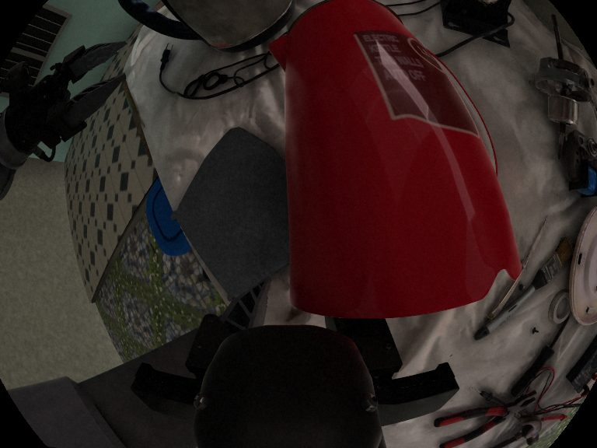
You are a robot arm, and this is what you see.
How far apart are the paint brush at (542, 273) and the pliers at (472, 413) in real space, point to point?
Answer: 20.4 cm
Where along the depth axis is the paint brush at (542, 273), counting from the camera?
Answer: 15.9 cm
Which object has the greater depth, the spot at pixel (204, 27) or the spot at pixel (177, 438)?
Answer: The spot at pixel (204, 27)
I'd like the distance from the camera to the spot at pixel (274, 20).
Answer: 24.4 cm
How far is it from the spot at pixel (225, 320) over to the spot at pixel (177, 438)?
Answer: 18.3 cm
